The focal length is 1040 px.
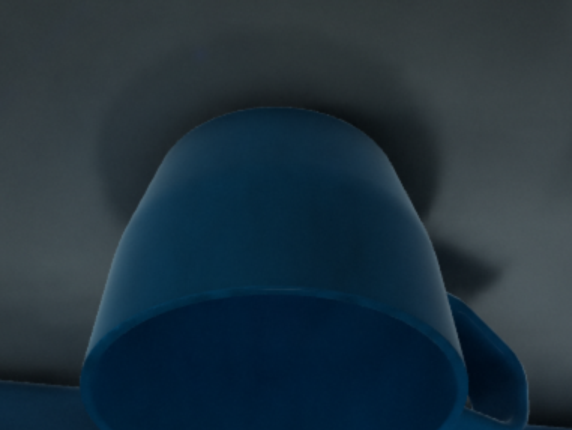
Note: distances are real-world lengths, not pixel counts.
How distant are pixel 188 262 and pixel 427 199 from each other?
0.187 feet

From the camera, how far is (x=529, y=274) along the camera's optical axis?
7.58 inches

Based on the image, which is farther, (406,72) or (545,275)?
(545,275)

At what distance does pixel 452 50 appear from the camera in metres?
0.151

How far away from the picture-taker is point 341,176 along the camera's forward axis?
0.145 meters

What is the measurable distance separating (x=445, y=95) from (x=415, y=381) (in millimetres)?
45

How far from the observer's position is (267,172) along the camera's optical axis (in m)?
0.143

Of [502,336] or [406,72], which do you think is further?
[502,336]

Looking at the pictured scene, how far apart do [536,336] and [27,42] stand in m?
0.115

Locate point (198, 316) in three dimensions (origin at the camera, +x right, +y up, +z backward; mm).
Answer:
(-15, -17, -178)

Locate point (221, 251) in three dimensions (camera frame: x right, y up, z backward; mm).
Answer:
(-8, -5, -132)

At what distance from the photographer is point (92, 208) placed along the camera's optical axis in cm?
17.8

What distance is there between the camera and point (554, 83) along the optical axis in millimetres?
156

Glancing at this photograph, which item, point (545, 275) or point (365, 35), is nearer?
point (365, 35)

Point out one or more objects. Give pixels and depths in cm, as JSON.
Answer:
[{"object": "blue mug", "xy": [320, 352], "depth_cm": 18.0}]

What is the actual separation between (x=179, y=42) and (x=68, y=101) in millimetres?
21

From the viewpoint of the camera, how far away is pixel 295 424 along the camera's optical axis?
174 millimetres

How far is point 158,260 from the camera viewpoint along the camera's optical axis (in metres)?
0.137
